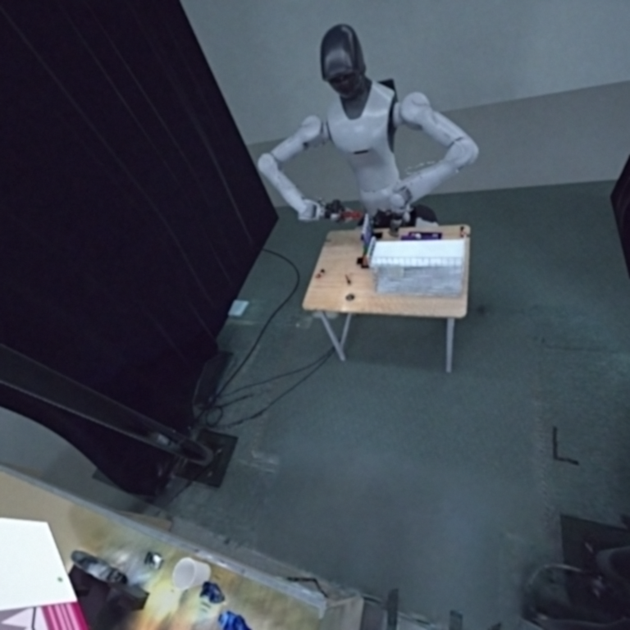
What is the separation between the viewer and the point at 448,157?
1.43 metres

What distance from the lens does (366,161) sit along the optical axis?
164.7cm

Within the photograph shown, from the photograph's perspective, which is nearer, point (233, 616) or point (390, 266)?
point (233, 616)

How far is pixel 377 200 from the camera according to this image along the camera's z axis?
1.85 m

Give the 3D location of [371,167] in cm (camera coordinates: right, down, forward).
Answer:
(28.1, -73.6, 169.0)

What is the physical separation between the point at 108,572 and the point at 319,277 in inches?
59.02

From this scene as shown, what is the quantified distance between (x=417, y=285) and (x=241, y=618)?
4.637ft

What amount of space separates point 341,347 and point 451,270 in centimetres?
88.6

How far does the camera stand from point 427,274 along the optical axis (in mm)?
1661

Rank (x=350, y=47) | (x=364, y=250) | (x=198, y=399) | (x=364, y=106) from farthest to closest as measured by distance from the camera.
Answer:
1. (x=198, y=399)
2. (x=364, y=250)
3. (x=364, y=106)
4. (x=350, y=47)

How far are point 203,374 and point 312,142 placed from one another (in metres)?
1.68

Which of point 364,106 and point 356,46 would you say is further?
point 364,106

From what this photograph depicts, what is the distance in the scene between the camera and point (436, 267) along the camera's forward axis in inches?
57.03

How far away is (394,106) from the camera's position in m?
1.48

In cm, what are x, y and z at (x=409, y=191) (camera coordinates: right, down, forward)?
(45.4, -59.1, 161.8)

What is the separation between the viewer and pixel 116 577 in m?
1.14

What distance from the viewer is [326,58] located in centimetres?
126.8
